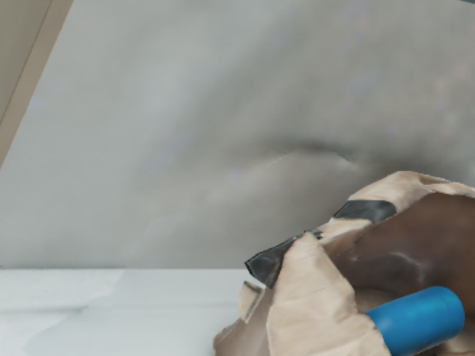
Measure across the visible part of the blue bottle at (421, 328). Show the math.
Physical span: about 3.3 cm
Edges: (407, 295), (430, 348)
Span in pixels = sqrt((430 - 407)^2 + (348 - 295)^2) = 58 px
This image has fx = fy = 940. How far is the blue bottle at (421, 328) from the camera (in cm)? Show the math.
Depth = focal length * physical span / span in pixels = 940 * 3.3 / 58 = 53.5 cm
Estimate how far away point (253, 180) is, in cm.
50.7
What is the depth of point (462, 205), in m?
0.57
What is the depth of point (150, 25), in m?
0.41
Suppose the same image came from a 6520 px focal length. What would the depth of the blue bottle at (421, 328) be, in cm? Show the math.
Depth = focal length * physical span / span in pixels = 6520 * 3.3 / 58 = 371.0 cm
